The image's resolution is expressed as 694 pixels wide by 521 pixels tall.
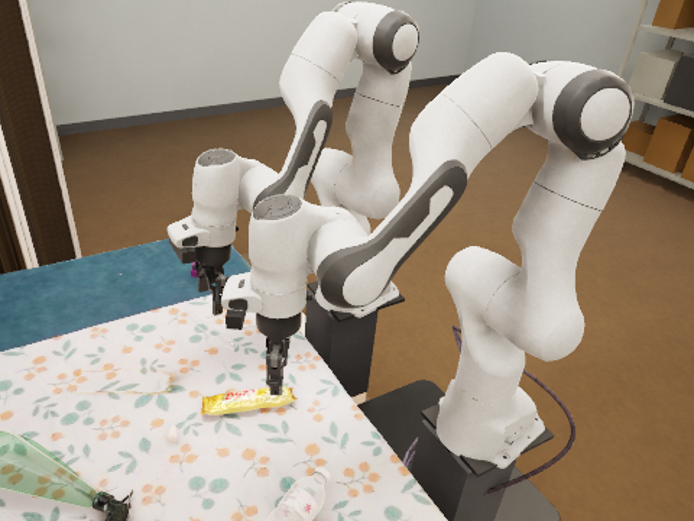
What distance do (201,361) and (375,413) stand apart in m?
0.804

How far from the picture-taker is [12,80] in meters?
1.752

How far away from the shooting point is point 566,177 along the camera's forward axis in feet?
2.829

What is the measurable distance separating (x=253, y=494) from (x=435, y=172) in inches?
25.44

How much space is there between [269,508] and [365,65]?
0.887 metres

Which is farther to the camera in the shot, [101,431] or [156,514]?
[101,431]

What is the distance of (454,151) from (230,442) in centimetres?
69.5

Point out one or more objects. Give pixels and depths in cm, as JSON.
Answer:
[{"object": "yellow snack packet", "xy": [262, 394], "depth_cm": 115.6}, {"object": "translucent bottle", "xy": [304, 498], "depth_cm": 93.1}]

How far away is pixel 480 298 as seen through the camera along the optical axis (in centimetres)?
95.6

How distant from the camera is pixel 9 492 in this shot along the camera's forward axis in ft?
3.128

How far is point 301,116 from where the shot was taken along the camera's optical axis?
3.467 feet

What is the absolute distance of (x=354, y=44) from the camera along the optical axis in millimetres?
1096

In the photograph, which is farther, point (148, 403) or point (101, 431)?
point (148, 403)

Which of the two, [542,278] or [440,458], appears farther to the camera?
[440,458]

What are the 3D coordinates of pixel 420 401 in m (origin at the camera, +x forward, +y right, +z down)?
(1.949, 0.247, 0.480)

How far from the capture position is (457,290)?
998 millimetres

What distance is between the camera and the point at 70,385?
45.99 inches

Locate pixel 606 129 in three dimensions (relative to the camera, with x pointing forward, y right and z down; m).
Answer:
(0.760, 0.336, -0.170)
